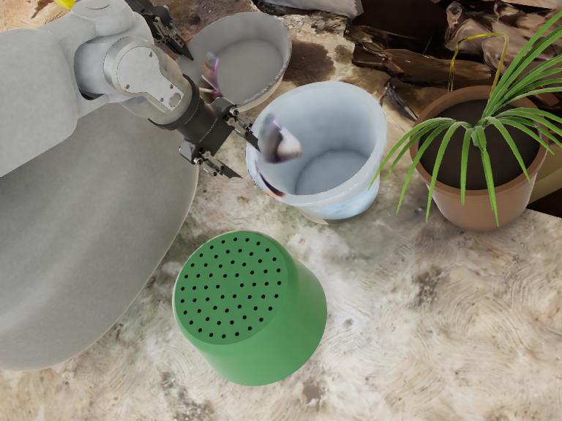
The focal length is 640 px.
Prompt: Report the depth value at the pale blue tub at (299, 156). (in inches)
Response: 44 inches, roughly.

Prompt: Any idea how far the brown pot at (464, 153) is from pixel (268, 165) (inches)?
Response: approx 15 inches

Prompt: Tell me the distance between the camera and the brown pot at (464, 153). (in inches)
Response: I'd estimate 30 inches.

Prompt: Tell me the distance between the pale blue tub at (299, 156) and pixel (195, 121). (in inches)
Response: My estimate is 15 inches.

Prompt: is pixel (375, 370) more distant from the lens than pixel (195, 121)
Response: yep

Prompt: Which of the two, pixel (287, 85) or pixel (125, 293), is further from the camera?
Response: Looks like pixel (287, 85).

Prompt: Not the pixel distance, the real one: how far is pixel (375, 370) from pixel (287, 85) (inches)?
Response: approx 23 inches

